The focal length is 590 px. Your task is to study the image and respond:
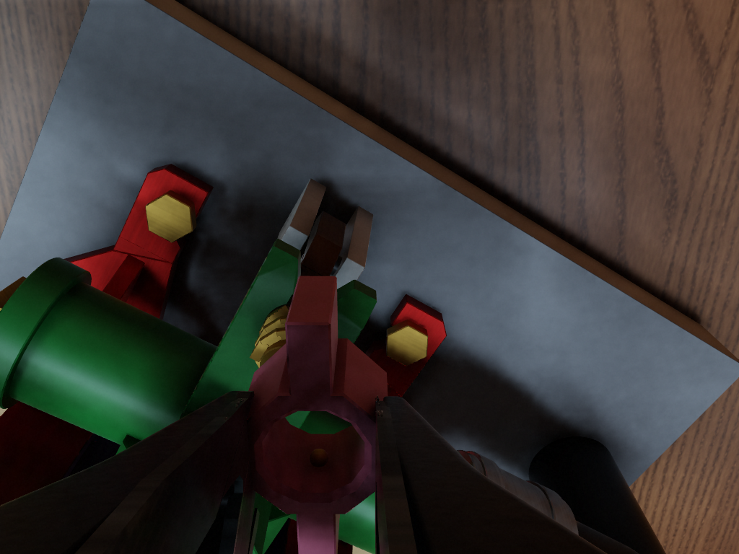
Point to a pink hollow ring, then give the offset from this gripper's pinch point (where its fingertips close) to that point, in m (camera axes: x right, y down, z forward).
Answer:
(286, 451), offset (-0.005, 0.004, 0.003)

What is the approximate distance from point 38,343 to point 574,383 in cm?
17.8

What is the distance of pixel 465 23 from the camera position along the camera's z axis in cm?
20.6

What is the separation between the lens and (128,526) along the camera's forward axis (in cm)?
4.3

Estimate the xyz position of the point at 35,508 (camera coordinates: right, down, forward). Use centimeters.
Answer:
(-2.6, 1.8, 4.7)

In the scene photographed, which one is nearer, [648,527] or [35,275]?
[35,275]

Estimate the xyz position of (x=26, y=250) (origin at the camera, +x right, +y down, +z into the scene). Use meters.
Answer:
(-0.117, -0.009, 0.203)

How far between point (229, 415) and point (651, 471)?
269 millimetres

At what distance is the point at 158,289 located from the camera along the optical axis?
0.658 feet

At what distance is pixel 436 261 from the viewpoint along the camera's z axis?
0.204 meters

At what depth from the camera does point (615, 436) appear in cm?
23.3

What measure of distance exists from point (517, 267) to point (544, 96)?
6.5 cm

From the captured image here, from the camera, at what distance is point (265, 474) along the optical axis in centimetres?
8.8

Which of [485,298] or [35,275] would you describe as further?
[485,298]

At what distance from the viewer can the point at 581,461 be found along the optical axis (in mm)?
220

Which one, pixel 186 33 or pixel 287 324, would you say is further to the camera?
pixel 186 33

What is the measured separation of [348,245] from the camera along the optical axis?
173 mm

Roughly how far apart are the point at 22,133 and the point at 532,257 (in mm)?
192
